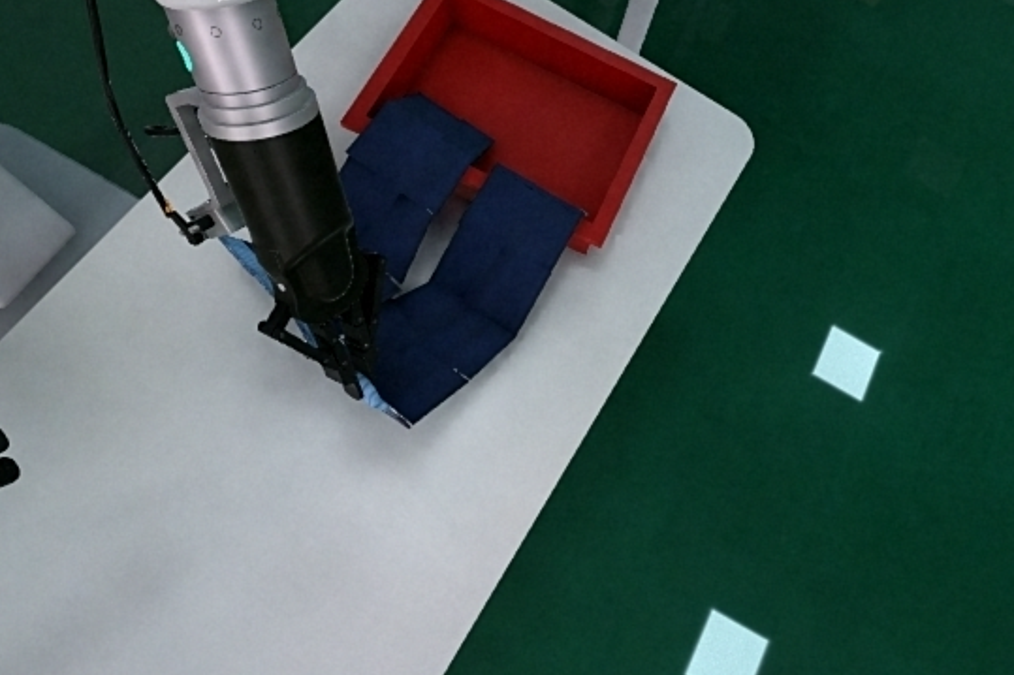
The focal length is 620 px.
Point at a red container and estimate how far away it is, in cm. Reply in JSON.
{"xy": [593, 96], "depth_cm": 87.5}
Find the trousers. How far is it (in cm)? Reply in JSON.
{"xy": [512, 264], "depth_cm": 74.1}
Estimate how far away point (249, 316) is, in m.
0.720
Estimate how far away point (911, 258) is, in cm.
180.7
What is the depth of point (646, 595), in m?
1.431
